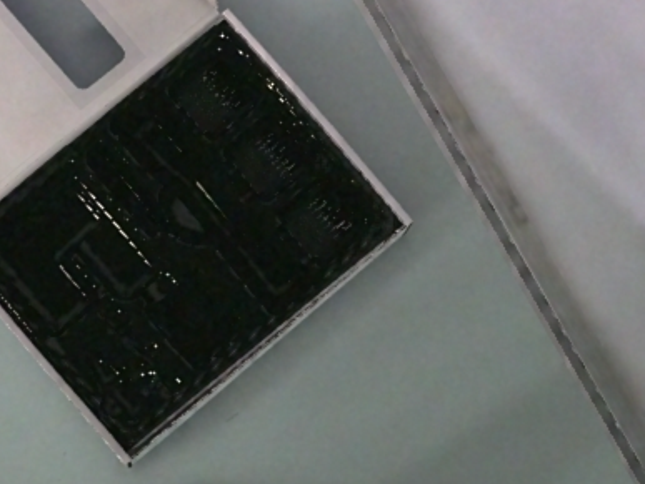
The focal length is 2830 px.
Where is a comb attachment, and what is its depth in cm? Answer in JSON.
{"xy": [212, 105], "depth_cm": 208.2}
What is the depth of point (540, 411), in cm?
210.5
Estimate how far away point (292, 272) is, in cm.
209.5
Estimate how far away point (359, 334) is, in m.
2.111
